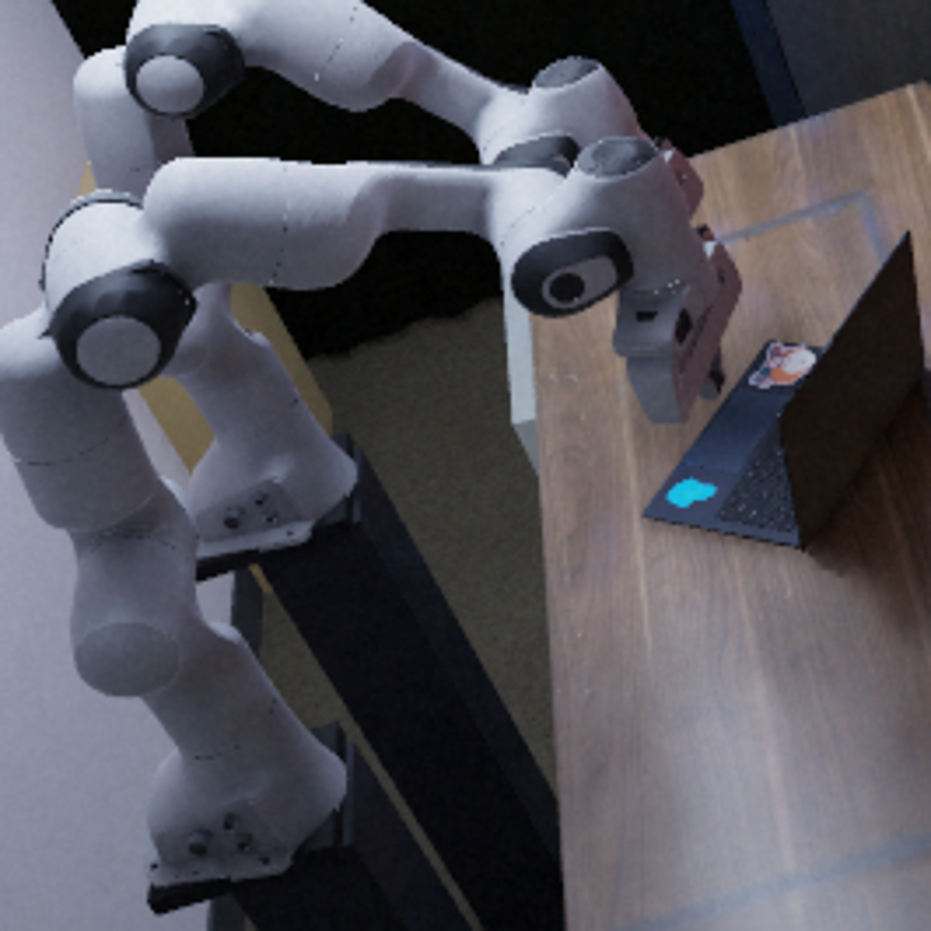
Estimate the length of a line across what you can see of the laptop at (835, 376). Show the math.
Real size ≈ 35.3 cm
Edges: (723, 531), (913, 270)
Size in the image = sqrt((913 - 723)^2 + (531 - 270)^2) = 323 px
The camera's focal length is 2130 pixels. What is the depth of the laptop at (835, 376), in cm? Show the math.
Distance = focal length * real size / size in the image = 2130 * 35.3 / 323 = 232.8 cm
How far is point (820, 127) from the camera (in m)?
2.915
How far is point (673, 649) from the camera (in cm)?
222.4
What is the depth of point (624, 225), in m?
1.912
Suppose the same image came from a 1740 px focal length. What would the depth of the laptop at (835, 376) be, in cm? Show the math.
Distance = focal length * real size / size in the image = 1740 * 35.3 / 323 = 190.2 cm
